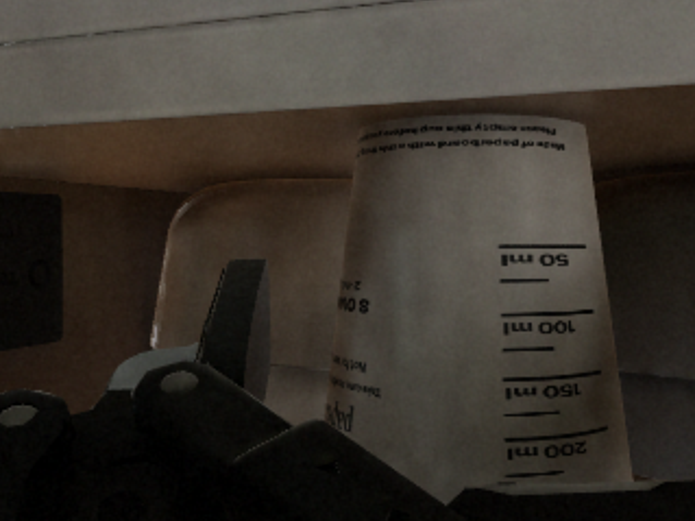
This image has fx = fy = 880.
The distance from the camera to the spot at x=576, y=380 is 0.170 m.
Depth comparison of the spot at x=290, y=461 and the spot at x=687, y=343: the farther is the spot at x=687, y=343.
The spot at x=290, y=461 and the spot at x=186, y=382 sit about 0.025 m from each other.
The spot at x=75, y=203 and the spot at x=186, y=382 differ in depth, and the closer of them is the spot at x=186, y=382.
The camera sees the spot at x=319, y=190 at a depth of 0.333 m.
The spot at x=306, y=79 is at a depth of 0.169 m.
